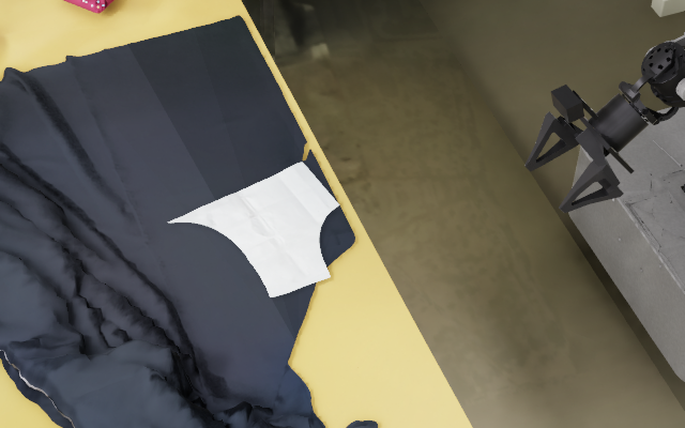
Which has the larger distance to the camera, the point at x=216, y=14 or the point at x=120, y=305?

point at x=216, y=14

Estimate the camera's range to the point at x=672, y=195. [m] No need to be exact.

2.7

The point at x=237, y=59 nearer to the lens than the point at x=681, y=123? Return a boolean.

True

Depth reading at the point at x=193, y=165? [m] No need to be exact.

2.1

